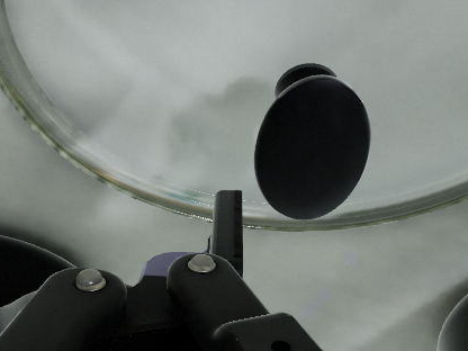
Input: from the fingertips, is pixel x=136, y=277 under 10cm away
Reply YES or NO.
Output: NO
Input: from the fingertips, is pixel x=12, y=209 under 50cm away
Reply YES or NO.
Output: YES
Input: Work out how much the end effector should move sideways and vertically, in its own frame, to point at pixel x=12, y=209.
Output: 13.9cm to the left, 7.0cm down
